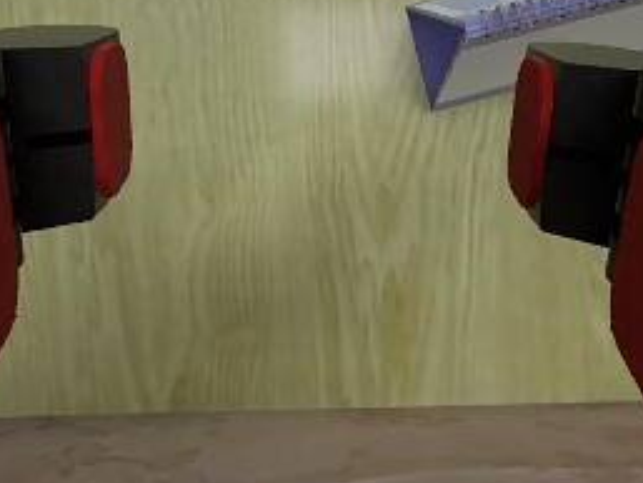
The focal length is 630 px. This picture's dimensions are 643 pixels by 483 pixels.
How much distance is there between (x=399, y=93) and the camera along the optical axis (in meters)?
0.48

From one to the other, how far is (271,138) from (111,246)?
153 millimetres

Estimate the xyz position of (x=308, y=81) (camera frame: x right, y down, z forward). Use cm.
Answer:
(-0.9, -12.6, 48.3)

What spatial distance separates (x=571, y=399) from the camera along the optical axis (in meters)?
0.53

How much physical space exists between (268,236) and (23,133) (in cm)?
38.1

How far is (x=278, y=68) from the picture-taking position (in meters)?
0.48

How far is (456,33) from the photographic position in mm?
473

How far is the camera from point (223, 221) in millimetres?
503

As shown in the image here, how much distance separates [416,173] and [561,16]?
0.19 metres

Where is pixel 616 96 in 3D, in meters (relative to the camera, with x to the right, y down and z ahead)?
(0.059, -0.029, 0.122)

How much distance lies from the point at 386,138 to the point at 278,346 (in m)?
0.19

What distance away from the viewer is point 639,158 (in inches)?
3.47

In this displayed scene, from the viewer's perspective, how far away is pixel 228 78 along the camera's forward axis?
0.48 meters

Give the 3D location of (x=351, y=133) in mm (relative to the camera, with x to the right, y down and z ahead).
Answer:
(24, -86, 490)

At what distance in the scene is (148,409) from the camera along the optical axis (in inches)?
20.94

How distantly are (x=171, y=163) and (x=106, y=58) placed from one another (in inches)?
14.51

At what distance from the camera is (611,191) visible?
0.424 ft

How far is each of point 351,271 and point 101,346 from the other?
0.683ft
